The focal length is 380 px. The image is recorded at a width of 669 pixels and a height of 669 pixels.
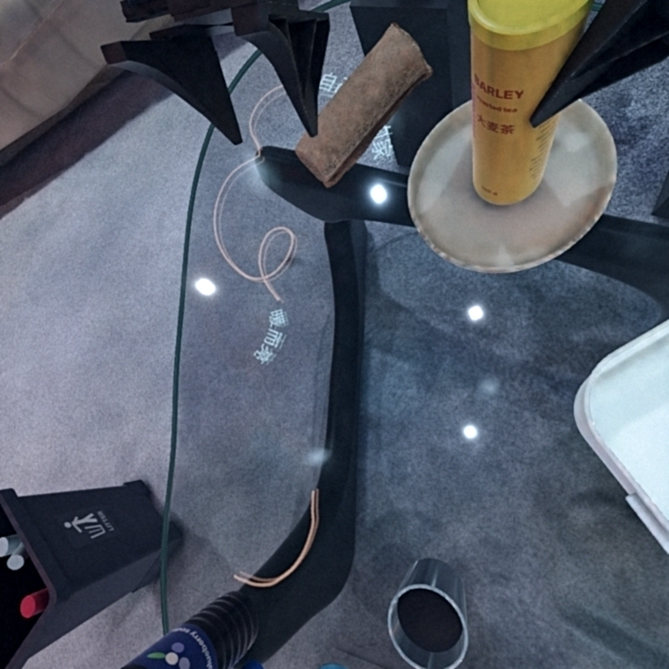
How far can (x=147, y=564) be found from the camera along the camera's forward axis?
0.823 metres

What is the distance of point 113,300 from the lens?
3.640 feet

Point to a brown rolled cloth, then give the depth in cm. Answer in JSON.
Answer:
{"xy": [380, 92], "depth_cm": 43.2}

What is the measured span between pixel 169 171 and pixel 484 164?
105.7 centimetres

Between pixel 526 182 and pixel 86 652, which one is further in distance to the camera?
pixel 86 652

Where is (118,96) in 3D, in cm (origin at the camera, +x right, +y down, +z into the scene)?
(-72.1, -79.3, 126.6)

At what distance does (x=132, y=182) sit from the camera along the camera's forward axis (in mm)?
1169

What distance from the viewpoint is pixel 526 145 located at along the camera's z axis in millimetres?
297

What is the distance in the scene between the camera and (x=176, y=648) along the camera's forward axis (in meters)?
0.326

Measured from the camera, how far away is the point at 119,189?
118.4 centimetres

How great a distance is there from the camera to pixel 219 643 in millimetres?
355

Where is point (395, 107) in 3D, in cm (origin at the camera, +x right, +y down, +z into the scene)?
(7.5, -27.8, 46.5)

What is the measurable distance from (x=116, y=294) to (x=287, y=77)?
104.4cm

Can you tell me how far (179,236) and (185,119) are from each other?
0.376m

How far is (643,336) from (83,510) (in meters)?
0.943

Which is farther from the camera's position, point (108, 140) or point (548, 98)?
point (108, 140)

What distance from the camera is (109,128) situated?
49.29 inches
